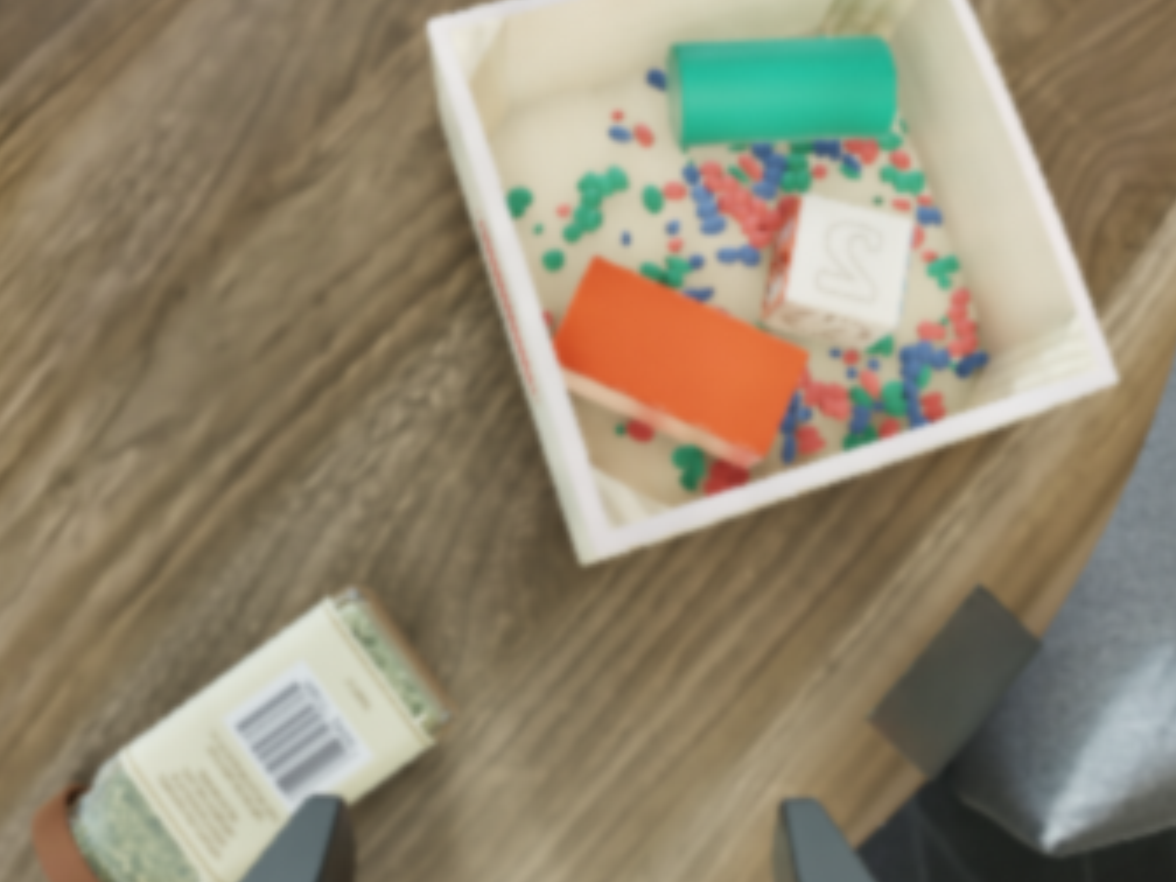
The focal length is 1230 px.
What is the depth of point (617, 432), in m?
0.32
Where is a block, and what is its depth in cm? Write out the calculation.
Location: (848, 253)
Opposite edges: (823, 339), (854, 207)
Size in pixels = sqrt((854 - 823)^2 + (339 - 207)^2) = 136 px
Physical size ≈ 3.7 cm
Distance = focal length * physical size / size in pixels = 1230 * 3.7 / 136 = 33.5 cm
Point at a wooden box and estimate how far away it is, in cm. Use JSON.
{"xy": [512, 64], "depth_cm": 30.7}
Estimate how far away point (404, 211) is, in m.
0.34
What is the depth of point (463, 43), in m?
0.28
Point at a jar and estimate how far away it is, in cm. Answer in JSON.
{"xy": [239, 785], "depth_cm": 26.9}
